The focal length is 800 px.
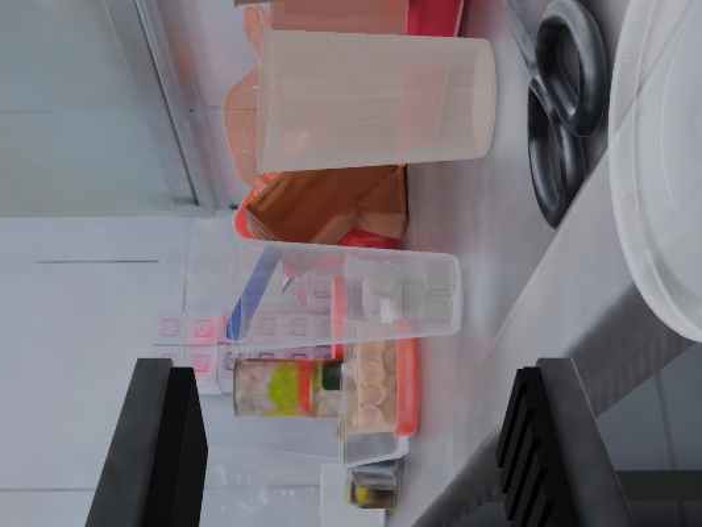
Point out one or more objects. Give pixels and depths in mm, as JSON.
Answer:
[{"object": "tin can", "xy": [293, 377], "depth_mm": 1096}, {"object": "clear plastic cup", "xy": [354, 294], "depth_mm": 546}, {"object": "small translucent cup", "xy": [323, 103], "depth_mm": 432}, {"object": "black handled scissors", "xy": [552, 86], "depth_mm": 302}]

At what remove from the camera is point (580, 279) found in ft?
0.83

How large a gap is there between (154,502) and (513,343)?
271 millimetres

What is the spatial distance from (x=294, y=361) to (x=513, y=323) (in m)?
0.80

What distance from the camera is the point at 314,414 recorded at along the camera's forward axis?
1108mm

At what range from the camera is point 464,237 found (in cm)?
54.9

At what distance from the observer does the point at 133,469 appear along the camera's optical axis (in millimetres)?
92

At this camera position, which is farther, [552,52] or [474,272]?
[474,272]

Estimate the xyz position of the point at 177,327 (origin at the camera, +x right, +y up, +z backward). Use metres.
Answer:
(-0.281, -0.103, -1.283)

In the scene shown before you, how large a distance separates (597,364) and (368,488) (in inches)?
33.42

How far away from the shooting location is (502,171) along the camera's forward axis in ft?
1.41

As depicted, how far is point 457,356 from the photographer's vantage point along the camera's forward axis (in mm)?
581

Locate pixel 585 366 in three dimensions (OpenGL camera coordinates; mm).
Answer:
(83, -37, -286)

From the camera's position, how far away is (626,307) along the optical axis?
0.761 feet

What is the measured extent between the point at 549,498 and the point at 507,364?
10.58 inches

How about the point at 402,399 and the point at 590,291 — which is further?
the point at 402,399

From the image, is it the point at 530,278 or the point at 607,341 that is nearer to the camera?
the point at 607,341

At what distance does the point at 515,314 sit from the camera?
34.0 centimetres
